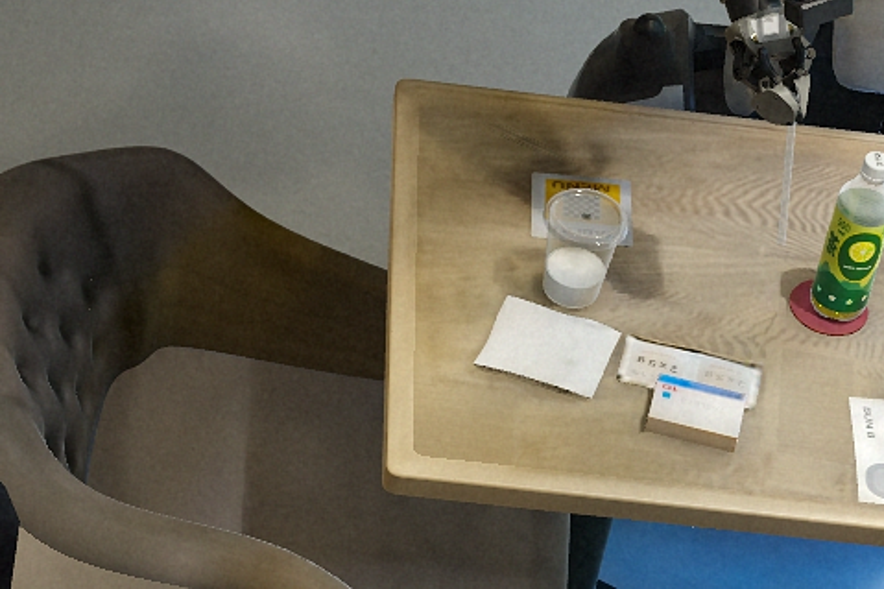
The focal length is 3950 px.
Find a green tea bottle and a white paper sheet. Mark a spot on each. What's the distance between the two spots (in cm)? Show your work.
Green tea bottle: pixel (853, 250), depth: about 429.0 cm
White paper sheet: pixel (536, 336), depth: about 426.3 cm
Difference in the image plane: about 35.7 cm
Depth difference = 429.0 - 426.3 = 2.7 cm
Distance = sqrt(difference in the image plane^2 + depth difference^2) = sqrt(35.7^2 + 2.7^2) = 35.8 cm
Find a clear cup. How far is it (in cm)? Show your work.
Location: (567, 266)
Opposite edges: (544, 267), (603, 279)
Size in the image = sqrt((603 - 544)^2 + (279 - 267)^2) = 60 px
Actual size: about 6.5 cm
Depth = focal length * actual size / size in the image = 3950 * 6.5 / 60 = 427.9 cm
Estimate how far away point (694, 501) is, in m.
4.12
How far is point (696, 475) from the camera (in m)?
4.15
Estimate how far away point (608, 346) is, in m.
4.27
